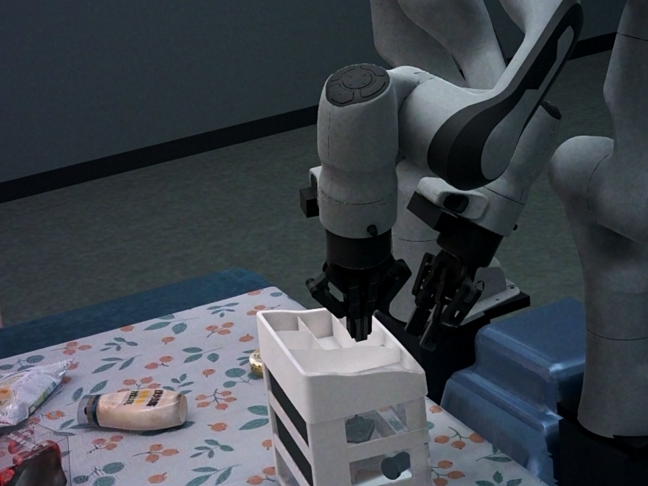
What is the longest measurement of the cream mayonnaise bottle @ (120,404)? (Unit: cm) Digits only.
13
